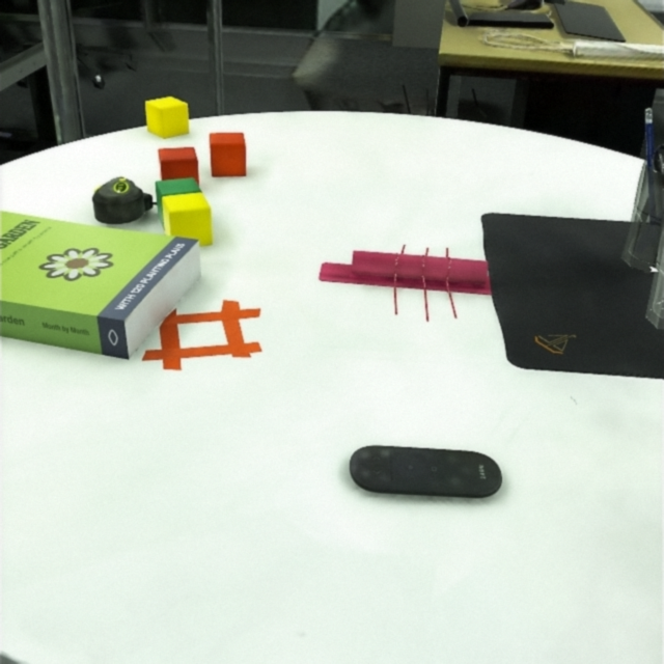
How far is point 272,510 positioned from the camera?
2.024ft

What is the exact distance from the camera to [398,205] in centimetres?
111.9

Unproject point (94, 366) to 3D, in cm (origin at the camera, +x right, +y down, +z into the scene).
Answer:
(-22.1, 3.2, 77.0)

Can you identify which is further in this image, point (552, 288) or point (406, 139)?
point (406, 139)

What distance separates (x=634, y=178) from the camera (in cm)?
123.8

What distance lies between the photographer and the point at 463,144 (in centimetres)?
134.5

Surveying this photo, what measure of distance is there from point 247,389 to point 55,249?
0.288 meters

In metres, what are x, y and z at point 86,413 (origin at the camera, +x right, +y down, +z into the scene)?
(-0.211, 0.070, 0.709)

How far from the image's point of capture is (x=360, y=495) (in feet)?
2.082

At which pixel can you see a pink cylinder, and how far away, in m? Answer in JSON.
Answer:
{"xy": [408, 275], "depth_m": 0.923}

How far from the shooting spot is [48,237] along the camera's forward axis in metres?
0.899

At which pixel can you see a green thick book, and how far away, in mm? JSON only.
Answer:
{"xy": [64, 295], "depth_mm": 795}

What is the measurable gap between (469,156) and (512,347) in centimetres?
56.2

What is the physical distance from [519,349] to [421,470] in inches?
8.84

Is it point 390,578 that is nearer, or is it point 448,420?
point 390,578

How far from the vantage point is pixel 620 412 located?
0.737 metres

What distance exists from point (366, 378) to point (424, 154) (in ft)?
2.073

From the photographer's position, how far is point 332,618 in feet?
1.756

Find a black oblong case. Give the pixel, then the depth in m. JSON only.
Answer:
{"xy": [394, 476], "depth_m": 0.640}

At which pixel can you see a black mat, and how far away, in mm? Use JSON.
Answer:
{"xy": [564, 326], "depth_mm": 858}

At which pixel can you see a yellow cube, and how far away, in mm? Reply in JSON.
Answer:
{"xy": [184, 213], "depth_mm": 962}

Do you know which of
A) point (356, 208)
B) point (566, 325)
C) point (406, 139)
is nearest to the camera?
point (566, 325)
